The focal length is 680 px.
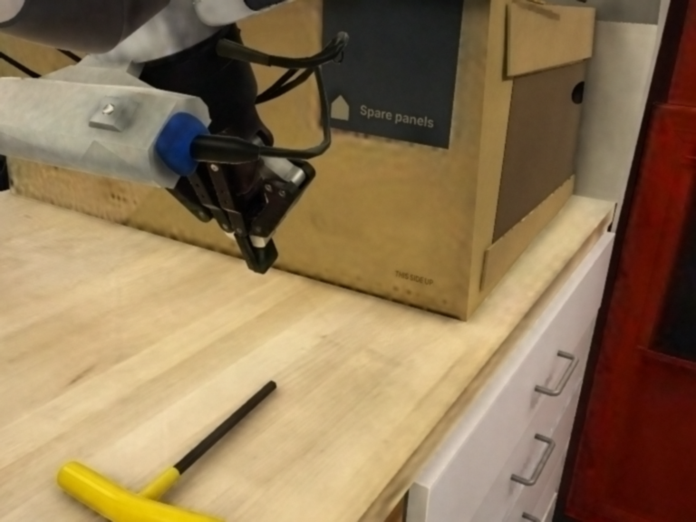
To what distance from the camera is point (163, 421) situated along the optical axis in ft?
1.789

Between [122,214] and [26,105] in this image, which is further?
[122,214]

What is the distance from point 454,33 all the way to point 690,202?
71.7cm

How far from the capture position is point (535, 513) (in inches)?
46.97

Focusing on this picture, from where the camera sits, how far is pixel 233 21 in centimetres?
33.9

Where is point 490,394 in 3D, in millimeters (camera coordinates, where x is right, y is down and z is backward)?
(142, 133, -680)

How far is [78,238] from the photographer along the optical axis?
35.53 inches

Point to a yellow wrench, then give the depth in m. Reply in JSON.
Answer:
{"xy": [75, 484], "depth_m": 0.452}

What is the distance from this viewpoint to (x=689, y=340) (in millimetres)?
1229

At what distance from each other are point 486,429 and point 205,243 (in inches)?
16.88

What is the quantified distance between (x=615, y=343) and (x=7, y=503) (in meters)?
1.118

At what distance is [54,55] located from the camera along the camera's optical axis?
3.021ft

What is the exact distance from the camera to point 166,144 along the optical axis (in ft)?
0.919

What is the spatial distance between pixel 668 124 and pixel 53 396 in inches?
40.22

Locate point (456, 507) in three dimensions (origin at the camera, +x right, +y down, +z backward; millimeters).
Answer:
(102, 232, -642)

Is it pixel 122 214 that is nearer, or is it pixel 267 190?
pixel 267 190

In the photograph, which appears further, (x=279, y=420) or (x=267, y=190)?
(x=279, y=420)

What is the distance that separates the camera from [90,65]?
34.3cm
